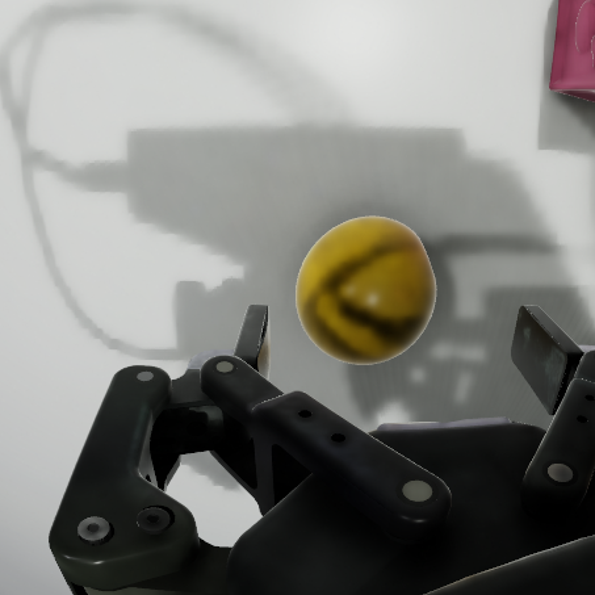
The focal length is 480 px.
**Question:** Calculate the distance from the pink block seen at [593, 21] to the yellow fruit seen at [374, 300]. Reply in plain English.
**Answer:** About 0.15 m, straight-line.

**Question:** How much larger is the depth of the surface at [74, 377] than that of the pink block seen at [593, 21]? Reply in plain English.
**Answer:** About 0.11 m further away.

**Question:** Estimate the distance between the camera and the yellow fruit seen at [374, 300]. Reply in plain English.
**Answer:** It's about 0.17 m away.

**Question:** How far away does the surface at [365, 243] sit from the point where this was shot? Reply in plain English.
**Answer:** 0.17 m, roughly.

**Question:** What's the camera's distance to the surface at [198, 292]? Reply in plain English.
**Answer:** Roughly 0.23 m from the viewpoint.

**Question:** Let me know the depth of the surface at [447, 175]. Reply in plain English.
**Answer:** Maybe 0.20 m.

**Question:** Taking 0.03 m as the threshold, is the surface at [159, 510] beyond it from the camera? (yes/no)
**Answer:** Yes.

